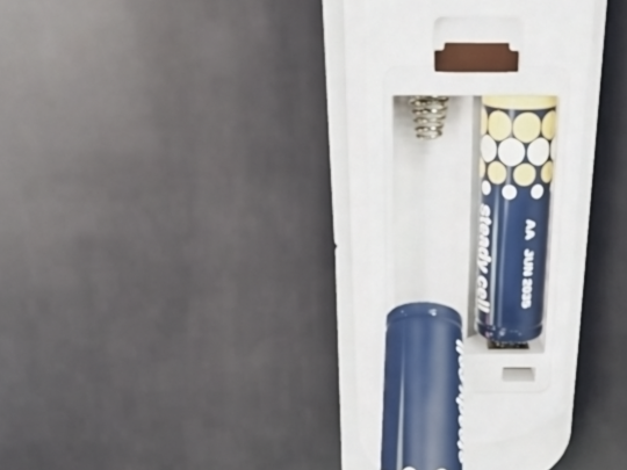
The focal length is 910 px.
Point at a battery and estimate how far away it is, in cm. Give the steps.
Pixel: (415, 433)
Opposite edges: (379, 453), (462, 453)
Span in the image = 462 - 379 = 83 px
Real span ≈ 1.4 cm
Depth = focal length × real span / span in the image = 910 × 1.4 / 83 = 15.3 cm
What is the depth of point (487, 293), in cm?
18.1
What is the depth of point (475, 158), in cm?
17.8
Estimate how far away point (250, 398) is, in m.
0.208
